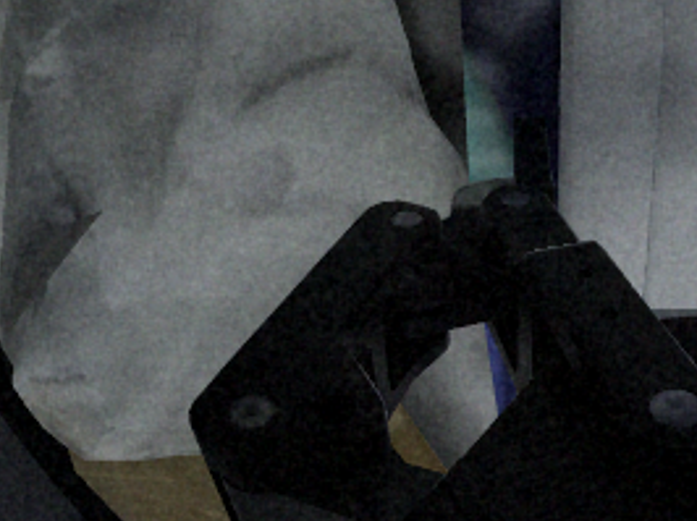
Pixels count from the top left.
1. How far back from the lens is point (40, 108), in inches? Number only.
8.1
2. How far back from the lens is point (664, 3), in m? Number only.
0.152
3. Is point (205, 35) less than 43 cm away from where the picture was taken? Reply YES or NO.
YES
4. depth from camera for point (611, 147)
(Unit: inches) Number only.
6.8
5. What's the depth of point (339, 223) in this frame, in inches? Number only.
9.5
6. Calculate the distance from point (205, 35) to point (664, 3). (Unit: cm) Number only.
13.7
